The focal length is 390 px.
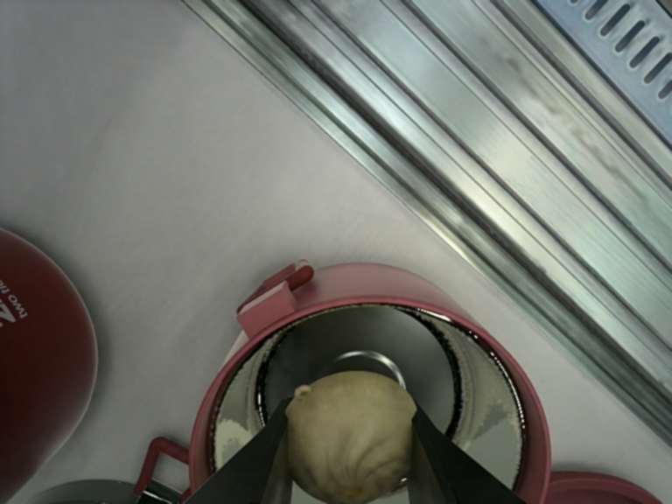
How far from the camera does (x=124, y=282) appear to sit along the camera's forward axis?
21.2 cm

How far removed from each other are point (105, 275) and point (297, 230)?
10.6 cm

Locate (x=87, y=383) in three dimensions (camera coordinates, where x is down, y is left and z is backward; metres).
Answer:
(0.065, 0.123, -0.194)

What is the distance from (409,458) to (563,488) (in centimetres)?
12.6

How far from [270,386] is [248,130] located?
0.447 feet

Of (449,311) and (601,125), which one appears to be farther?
(601,125)

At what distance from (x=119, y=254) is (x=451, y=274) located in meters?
0.178

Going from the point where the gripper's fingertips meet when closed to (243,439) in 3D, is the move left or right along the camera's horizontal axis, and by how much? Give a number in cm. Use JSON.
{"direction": "left", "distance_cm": 5.3}

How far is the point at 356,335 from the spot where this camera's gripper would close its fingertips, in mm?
49

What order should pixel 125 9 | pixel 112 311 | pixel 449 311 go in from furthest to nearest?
pixel 112 311, pixel 125 9, pixel 449 311

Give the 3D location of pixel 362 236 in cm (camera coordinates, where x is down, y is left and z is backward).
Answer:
(-0.8, -1.4, -21.0)

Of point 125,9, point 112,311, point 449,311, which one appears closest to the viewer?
point 449,311

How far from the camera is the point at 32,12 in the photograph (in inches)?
7.52

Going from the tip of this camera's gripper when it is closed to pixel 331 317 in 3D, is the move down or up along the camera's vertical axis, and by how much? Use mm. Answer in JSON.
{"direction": "up", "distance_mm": 44}

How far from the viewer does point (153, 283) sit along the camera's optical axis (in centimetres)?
21.3

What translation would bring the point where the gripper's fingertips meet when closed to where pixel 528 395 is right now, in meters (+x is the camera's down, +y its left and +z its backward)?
(-0.022, -0.071, 0.020)

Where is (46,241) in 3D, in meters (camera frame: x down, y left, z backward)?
(-0.005, 0.153, -0.208)

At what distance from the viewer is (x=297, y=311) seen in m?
0.147

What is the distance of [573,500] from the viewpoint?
0.767 feet

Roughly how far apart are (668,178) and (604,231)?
0.138 feet

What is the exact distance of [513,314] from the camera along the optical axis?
218mm

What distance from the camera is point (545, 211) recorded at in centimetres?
20.7

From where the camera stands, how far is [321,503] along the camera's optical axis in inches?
8.49

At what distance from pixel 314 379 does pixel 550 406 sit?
137mm

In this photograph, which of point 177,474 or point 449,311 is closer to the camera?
point 449,311

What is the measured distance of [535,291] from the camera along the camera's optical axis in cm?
22.7

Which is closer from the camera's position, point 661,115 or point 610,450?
point 661,115
